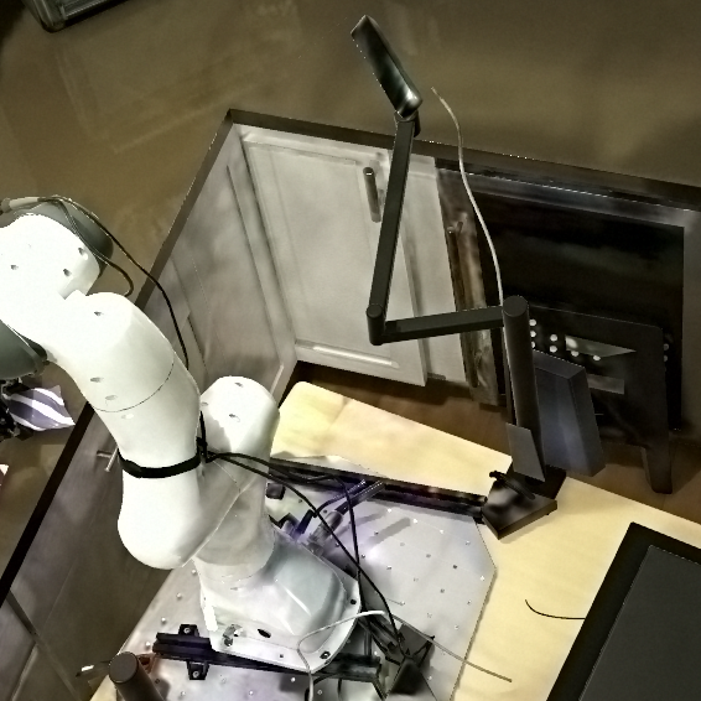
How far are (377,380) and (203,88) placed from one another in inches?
36.73

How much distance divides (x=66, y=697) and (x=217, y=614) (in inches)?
21.46

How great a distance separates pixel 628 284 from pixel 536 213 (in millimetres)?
223

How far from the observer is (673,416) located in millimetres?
3265

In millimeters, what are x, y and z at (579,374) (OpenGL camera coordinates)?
(301, -32, -2225)

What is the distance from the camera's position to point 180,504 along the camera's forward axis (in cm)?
199.3

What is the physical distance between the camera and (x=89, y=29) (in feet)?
9.772

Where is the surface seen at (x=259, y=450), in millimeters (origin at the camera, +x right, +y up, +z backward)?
(-108, -119, -2071)

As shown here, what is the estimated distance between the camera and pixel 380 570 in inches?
93.69

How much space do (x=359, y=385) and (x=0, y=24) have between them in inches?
42.43

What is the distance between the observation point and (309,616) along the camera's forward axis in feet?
7.368

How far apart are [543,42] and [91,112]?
0.773m

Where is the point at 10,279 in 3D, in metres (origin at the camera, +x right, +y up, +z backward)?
(-0.364, 0.078, -1.850)

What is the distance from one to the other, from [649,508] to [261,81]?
1007 mm

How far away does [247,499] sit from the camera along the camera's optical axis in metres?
2.123

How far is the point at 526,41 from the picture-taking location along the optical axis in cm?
282.9

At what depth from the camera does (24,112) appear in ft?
9.467

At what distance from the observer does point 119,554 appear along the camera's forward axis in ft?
9.200
